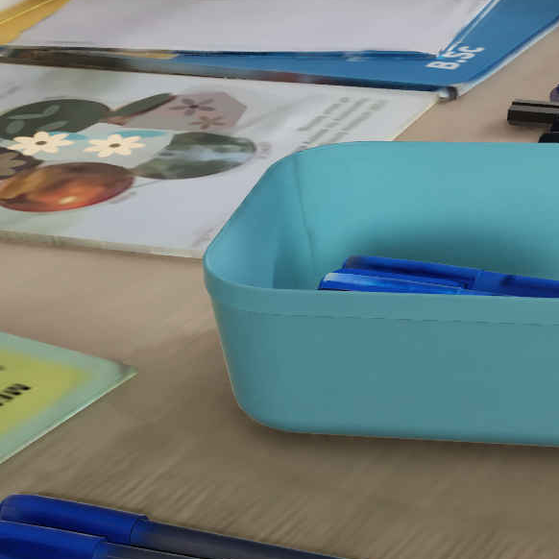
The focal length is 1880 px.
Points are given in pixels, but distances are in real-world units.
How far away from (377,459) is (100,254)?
18.9 cm

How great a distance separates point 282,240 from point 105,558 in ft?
0.53

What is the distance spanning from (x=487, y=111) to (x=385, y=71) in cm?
6.3

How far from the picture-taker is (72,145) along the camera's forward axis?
0.77 m

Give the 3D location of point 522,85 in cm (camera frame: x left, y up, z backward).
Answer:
(-10.4, 8.3, -80.7)

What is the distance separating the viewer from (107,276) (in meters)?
0.65

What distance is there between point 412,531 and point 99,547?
0.264ft

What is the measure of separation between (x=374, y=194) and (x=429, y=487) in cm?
13.7

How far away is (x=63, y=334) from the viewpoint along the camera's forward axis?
0.61m

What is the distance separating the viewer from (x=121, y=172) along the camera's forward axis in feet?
2.42

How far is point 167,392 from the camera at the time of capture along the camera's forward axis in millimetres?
566

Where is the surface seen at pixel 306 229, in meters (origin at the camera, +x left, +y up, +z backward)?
(-0.009, 0.016, -0.608)

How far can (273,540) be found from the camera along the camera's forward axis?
483 millimetres

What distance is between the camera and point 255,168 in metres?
0.73

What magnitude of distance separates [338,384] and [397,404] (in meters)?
0.02

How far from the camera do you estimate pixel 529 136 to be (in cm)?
74.7

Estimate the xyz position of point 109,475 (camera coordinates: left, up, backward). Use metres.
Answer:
(0.047, -0.055, -0.521)

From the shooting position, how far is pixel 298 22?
899 mm
